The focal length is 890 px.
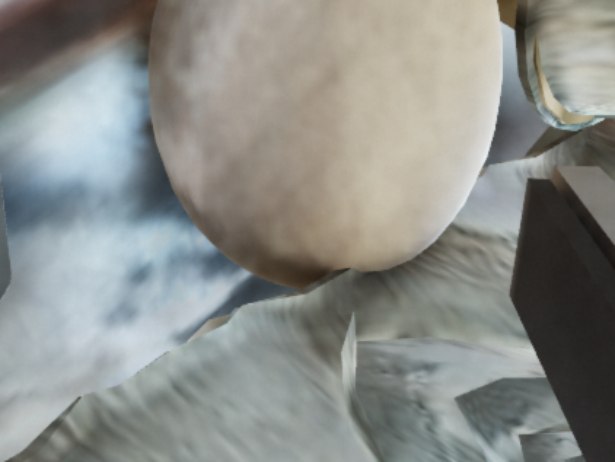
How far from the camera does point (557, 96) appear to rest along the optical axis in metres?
0.111

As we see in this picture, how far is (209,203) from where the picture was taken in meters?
0.100

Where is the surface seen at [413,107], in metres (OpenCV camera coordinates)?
(0.010, -0.012, 0.088)

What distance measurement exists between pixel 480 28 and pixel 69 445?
5.7 cm

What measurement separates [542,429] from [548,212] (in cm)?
10.0

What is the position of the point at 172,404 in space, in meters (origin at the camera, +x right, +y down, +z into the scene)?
(-0.013, 0.017, 0.087)

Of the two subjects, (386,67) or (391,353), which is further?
(391,353)

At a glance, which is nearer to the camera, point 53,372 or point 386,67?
point 386,67

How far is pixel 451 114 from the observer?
91 mm

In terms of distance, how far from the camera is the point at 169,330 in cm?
14.2

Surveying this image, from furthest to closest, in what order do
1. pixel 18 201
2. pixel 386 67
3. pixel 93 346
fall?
pixel 93 346
pixel 18 201
pixel 386 67

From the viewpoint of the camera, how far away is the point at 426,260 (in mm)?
111

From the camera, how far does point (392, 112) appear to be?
3.44 inches

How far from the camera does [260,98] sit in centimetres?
8.7

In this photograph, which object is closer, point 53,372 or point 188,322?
point 53,372

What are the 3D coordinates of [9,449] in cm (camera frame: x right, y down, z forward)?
(-4.2, 3.1, 12.4)

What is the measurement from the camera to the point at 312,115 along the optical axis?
86 millimetres

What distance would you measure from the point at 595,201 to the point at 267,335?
3.9 cm

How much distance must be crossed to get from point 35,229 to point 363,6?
0.178ft

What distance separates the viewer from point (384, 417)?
14.0 cm

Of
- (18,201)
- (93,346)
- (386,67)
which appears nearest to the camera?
(386,67)

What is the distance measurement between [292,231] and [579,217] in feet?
0.109
